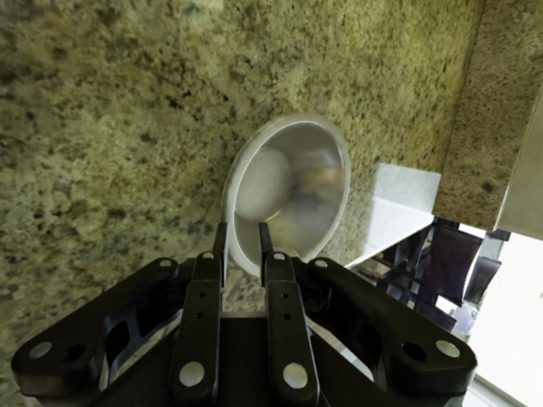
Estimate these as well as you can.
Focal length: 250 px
- What's the depth to the surface at 157,11?
A: 140 mm B: 252 mm C: 452 mm
- A: 140 mm
- The chair @ 447,264 vs the surface at 218,308, which is nearer the lens?
A: the surface at 218,308 B: the chair @ 447,264
- A: the surface at 218,308
- Taking the surface at 161,374 as the reference, how far behind it is the surface at 126,63 in depth?
A: 128 mm B: 71 mm
- B: 71 mm
- For the log: distance between the surface at 161,374 and the chair @ 447,264?
A: 1839 mm B: 903 mm C: 7624 mm D: 3745 mm
- A: 1839 mm
- Q: distance between the surface at 344,396 and the surface at 218,308?
A: 41 mm B: 62 mm C: 95 mm
- A: 41 mm
- Quick check: how far is the surface at 465,7 from the surface at 153,249?
A: 1053 mm B: 587 mm
- B: 587 mm
- Nearer to camera: the surface at 465,7, or the surface at 153,249?
A: the surface at 465,7 B: the surface at 153,249
- B: the surface at 153,249
- What's the camera depth reading for the surface at 344,396?
A: 147 mm B: 101 mm C: 69 mm D: 47 mm
- C: 69 mm
